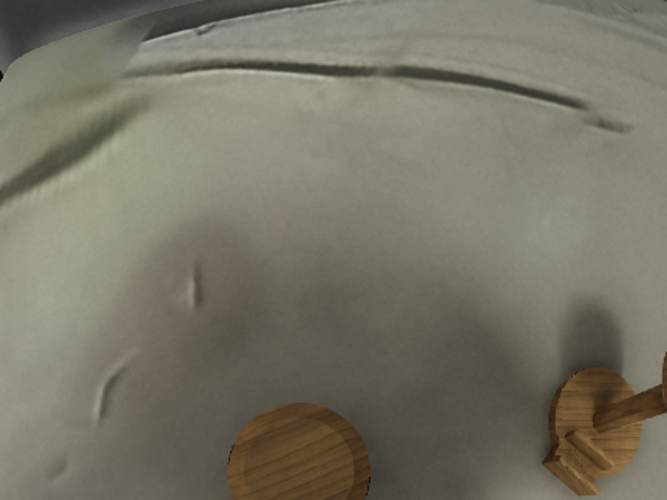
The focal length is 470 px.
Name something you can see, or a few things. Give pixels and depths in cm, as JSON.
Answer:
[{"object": "wooden stand", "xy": [318, 493], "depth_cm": 10.6}]

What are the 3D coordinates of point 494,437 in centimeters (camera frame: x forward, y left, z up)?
(18.3, -7.1, -7.9)

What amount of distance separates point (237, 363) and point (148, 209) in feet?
0.309

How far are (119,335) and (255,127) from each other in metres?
0.136

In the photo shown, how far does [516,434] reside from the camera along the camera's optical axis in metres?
0.184

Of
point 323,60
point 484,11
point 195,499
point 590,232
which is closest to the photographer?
point 195,499

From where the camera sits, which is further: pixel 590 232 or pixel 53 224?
pixel 590 232

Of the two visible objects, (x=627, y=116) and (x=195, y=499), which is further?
(x=627, y=116)

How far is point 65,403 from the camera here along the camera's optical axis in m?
0.174

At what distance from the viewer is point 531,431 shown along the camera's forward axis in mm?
185

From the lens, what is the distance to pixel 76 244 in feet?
0.698

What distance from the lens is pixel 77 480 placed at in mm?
158

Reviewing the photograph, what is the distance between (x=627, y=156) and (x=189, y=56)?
0.304 m

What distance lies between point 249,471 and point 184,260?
12.8 centimetres

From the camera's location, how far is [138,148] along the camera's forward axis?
245 millimetres

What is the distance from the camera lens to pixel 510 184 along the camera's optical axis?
251 millimetres

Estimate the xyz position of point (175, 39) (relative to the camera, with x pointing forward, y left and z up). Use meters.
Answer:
(0.297, 0.109, 0.152)

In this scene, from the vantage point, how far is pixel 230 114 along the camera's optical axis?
261 mm
